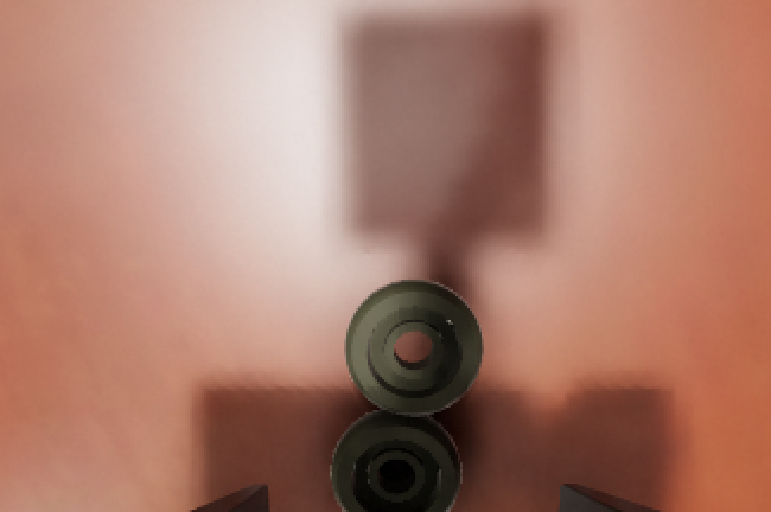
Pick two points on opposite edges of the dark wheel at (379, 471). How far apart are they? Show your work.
Actual size ≈ 2.7 cm
Edges: (332, 466), (460, 481)
Size in pixels = √((460 − 332)² + (481 − 466)²) = 129 px
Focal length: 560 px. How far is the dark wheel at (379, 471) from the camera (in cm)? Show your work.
Depth = focal length × actual size ÷ size in pixels = 560 × 2.7 ÷ 129 = 11.7 cm
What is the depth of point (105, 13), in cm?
10.4
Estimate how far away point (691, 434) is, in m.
0.123
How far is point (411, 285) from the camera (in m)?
0.108
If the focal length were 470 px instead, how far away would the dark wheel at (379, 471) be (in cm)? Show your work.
Depth = focal length × actual size ÷ size in pixels = 470 × 2.7 ÷ 129 = 9.8 cm
